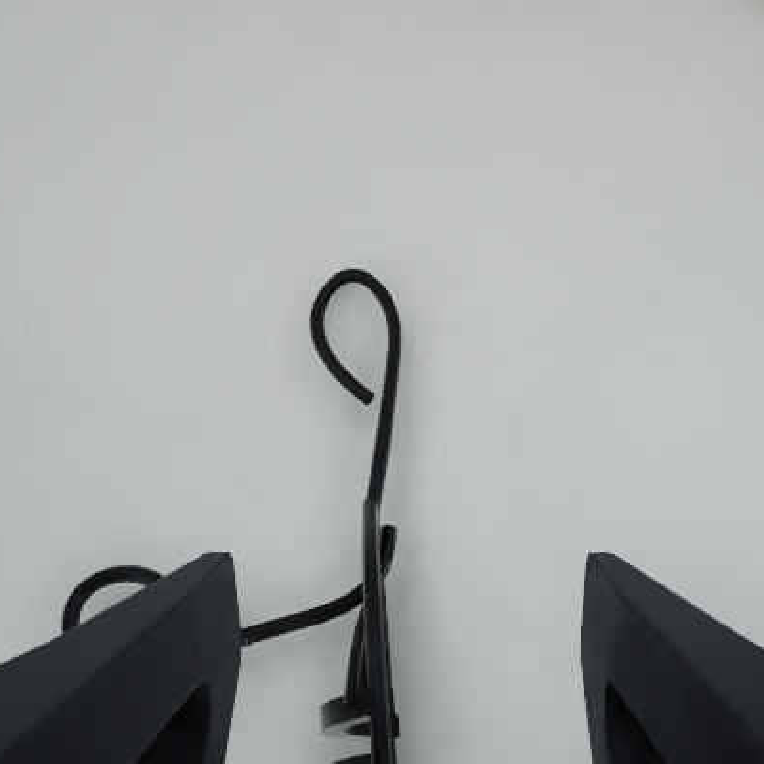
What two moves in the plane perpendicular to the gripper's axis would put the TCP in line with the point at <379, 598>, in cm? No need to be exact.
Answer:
Go 1 centimeter to the left and 2 centimeters down.
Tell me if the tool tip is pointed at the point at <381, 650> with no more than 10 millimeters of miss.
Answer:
No
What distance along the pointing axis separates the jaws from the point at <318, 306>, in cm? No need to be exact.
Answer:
10 centimeters more.
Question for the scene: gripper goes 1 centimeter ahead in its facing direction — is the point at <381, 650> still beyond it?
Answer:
Yes
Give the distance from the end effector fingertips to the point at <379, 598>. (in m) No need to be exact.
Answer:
About 0.03 meters.
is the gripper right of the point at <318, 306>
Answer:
Yes
